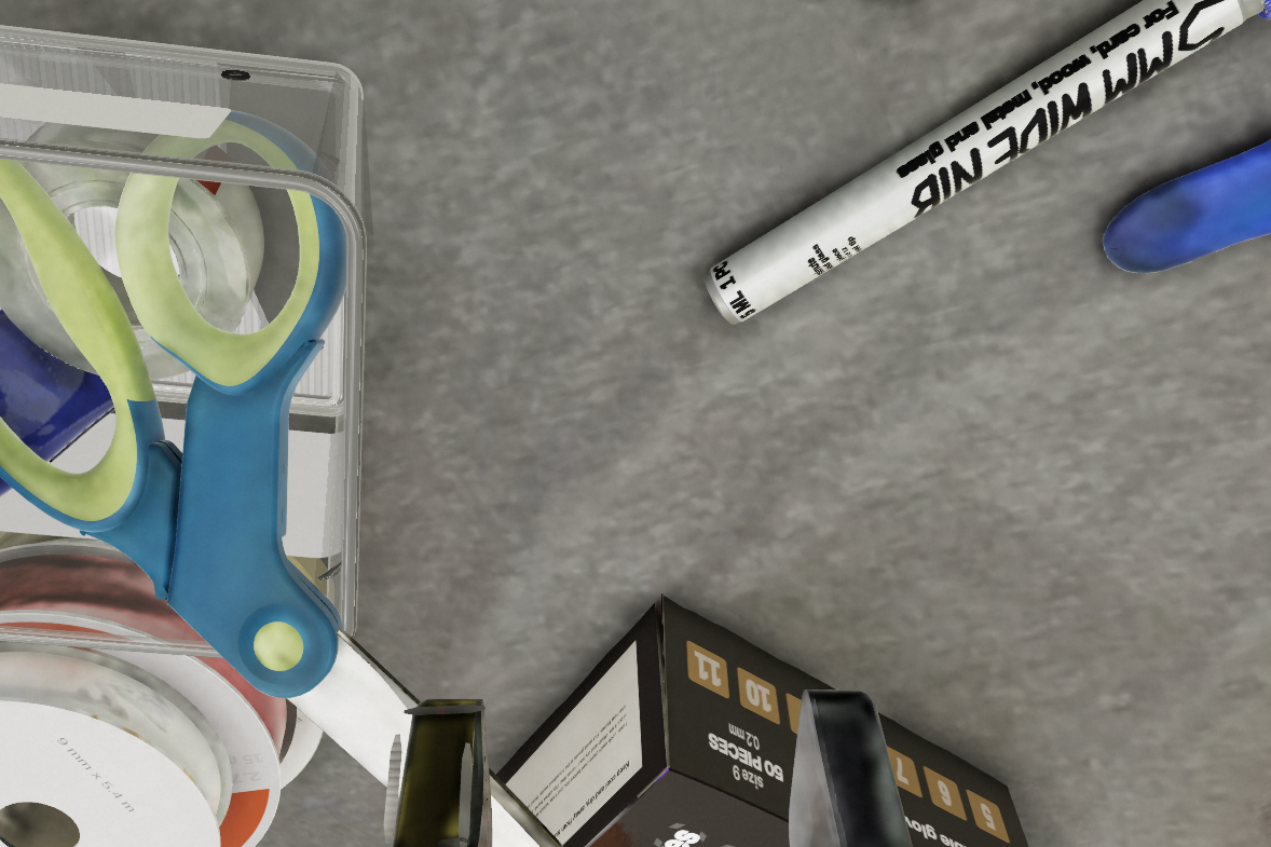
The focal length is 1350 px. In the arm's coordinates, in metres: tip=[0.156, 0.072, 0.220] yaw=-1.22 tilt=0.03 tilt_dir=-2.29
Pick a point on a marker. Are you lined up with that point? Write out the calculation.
Marker: at (1164, 32)
Going straight down, the gripper lands at: (598, 139)
Error right in the image ≈ 0.106 m
Error up in the image ≈ 0.026 m
Image right, in the arm's axes = (cos(yaw), sin(yaw)) = (cos(-1.22), sin(-1.22)) = (0.344, -0.939)
Image up, in the arm's axes = (-sin(yaw), cos(yaw)) = (0.939, 0.344)
Move = error right × image right + error up × image up = 0.106 × (0.344, -0.939) + 0.026 × (0.939, 0.344) = (0.061, -0.091) m
New position = tip + move = (0.156, 0.072) + (0.061, -0.091) = (0.217, -0.019) m
Length of the move = √(0.061² + (-0.091)²) = 0.110 m
Lined up (within 0.02 m)? 0.110 ≥ 0.02, so no
